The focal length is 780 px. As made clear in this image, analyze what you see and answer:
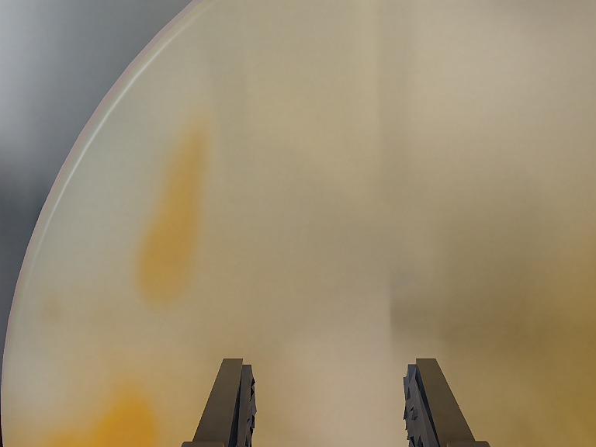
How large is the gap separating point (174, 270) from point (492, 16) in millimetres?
110

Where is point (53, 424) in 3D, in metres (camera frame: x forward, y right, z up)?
(0.242, -0.075, -0.062)

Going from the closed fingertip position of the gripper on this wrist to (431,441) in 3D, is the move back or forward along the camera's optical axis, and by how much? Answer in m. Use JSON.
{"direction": "back", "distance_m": 0.032}

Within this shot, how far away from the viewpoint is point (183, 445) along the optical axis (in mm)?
135

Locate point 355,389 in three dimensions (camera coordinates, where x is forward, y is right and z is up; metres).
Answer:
(0.235, 0.017, -0.050)

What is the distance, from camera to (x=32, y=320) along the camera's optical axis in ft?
0.754

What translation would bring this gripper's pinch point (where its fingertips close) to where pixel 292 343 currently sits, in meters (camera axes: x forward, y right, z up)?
(0.054, -0.009, 0.003)

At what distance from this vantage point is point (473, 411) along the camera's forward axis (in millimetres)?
236

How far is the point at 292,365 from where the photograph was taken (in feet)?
0.763

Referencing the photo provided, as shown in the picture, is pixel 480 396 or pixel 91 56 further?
pixel 91 56

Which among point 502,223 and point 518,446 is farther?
point 518,446

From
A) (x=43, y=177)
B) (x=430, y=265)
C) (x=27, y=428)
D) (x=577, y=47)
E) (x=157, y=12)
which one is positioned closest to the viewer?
(x=577, y=47)

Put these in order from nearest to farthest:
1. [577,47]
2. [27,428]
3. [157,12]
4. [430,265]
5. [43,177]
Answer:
[577,47]
[430,265]
[27,428]
[157,12]
[43,177]

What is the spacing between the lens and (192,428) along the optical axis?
241 mm

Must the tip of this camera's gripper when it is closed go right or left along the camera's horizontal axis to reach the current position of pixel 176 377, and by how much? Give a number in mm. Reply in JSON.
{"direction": "left", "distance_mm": 44}

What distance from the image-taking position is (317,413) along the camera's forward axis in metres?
0.238

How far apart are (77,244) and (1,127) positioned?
0.306 feet

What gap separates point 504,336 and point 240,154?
0.305ft

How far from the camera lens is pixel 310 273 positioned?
0.222 metres

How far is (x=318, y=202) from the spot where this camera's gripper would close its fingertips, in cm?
5.8

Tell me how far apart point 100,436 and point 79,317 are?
1.62 inches

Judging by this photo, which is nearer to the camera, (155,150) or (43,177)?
(155,150)

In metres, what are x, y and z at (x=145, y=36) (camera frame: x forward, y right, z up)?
(0.277, -0.054, 0.066)

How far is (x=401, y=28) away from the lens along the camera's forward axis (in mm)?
198

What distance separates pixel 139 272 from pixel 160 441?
0.057 meters

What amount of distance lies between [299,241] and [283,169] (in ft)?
0.070

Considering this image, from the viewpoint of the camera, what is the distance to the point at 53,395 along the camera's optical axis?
239 millimetres
